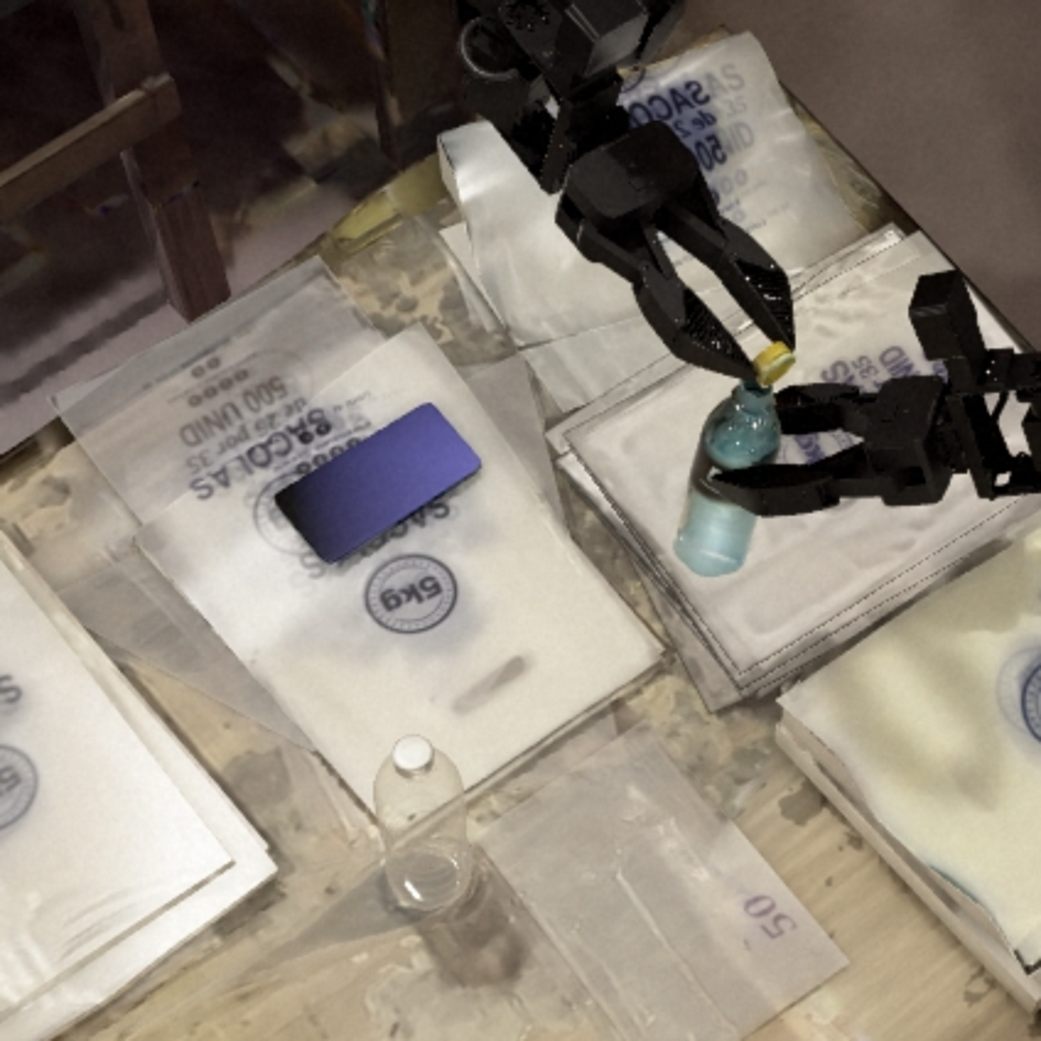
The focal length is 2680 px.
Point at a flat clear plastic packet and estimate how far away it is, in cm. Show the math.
Location: (649, 831)
Edges: (567, 773), (758, 1028)
Size in the image = √((758 − 567)² + (1028 − 773)²) = 319 px
True size ≈ 24.5 cm
Distance = focal length × true size ÷ size in the image = 2680 × 24.5 ÷ 319 = 205.8 cm
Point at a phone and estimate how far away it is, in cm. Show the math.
Location: (325, 506)
Edges: (299, 534), (456, 430)
Size in the image = √((456 − 299)² + (534 − 430)²) = 188 px
True size ≈ 15.0 cm
Distance = focal length × true size ÷ size in the image = 2680 × 15.0 ÷ 188 = 213.8 cm
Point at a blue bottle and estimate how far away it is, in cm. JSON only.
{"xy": [698, 546], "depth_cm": 196.4}
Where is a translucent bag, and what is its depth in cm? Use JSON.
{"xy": [175, 649], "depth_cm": 204.0}
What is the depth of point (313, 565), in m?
2.067
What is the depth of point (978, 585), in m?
1.970
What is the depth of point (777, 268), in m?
1.681
